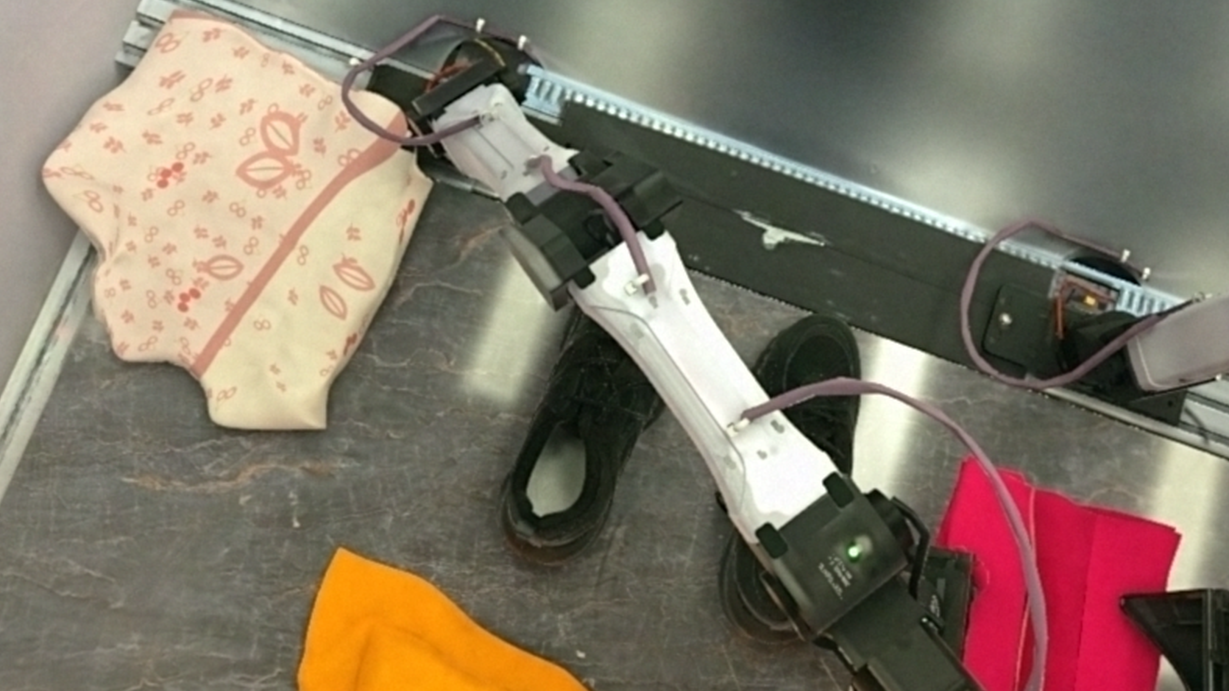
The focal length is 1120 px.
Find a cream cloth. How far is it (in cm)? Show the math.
Position in the image: (267, 251)
Opposite edges: (81, 120), (372, 317)
Size in the image = √((372 - 81)² + (317 - 120)²) = 351 px
Physical size ≈ 28.9 cm
Distance from the camera = focal length × physical size / size in the image = 1120 × 28.9 / 351 = 92.2 cm
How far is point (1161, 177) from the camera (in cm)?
110.2
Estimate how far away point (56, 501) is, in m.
0.936
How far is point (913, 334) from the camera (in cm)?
104.6
